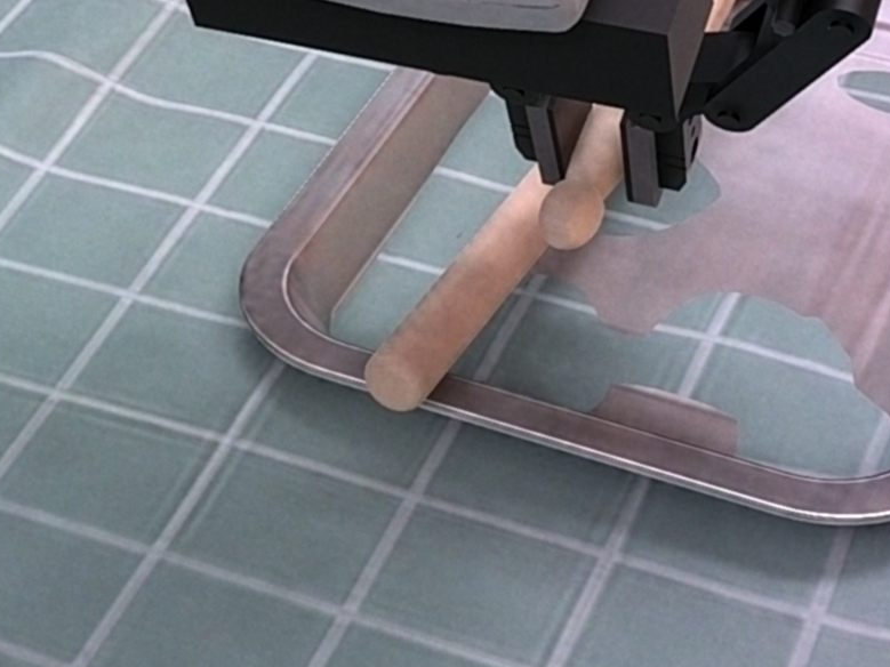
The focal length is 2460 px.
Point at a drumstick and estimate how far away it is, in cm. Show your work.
Pixel: (435, 328)
Opposite edges: (444, 271), (493, 312)
Apparent span = √((493 - 444)² + (312 - 271)²) = 64 px
Actual span ≈ 1.5 cm
Distance = focal length · actual span / apparent span = 2460 · 1.5 / 64 = 57.7 cm
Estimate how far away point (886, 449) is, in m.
0.574
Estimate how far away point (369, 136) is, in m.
0.660
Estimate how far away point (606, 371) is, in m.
0.603
